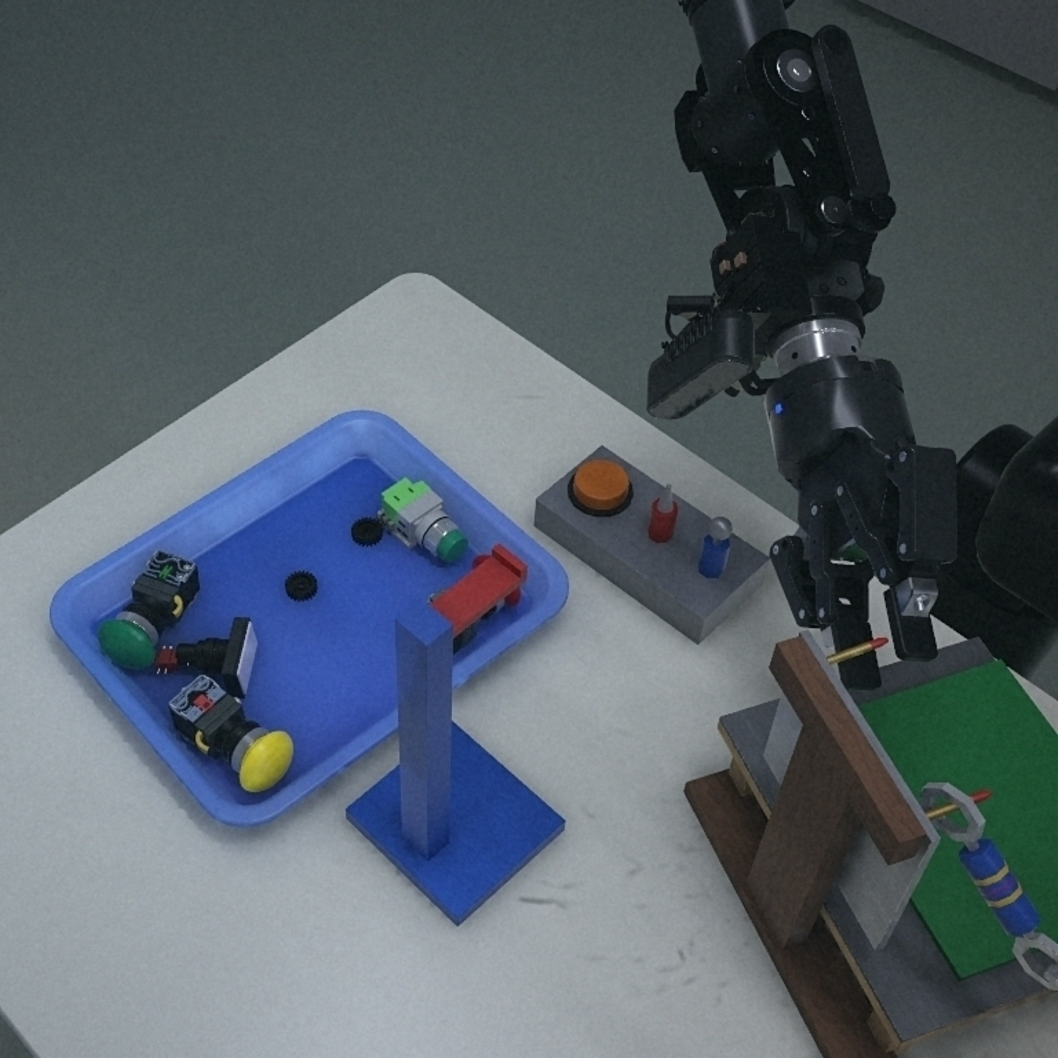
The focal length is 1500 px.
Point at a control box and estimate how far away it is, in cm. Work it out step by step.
Pixel: (617, 522)
Edge pixels: (562, 477), (739, 606)
Size in pixels = sqrt((739 - 562)^2 + (606 - 477)^2) = 219 px
Physical size: about 14.8 cm
Distance from the camera = focal length * physical size / size in pixels = 1500 * 14.8 / 219 = 101.4 cm
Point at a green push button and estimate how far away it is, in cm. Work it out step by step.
Pixel: (128, 639)
Edge pixels: (114, 661), (185, 558)
Size in pixels = sqrt((185 - 114)^2 + (661 - 558)^2) = 125 px
Physical size: about 8.6 cm
Distance from the camera = focal length * physical size / size in pixels = 1500 * 8.6 / 125 = 103.2 cm
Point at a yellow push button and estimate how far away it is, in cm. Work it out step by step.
Pixel: (272, 758)
Edge pixels: (181, 691), (282, 775)
Size in pixels = sqrt((282 - 181)^2 + (775 - 691)^2) = 131 px
Physical size: about 8.5 cm
Distance from the camera = focal length * physical size / size in pixels = 1500 * 8.5 / 131 = 97.3 cm
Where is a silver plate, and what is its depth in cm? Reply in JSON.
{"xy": [890, 893], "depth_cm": 71.9}
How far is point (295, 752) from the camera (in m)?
0.936
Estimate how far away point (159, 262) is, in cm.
233.4
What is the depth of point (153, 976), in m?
0.851
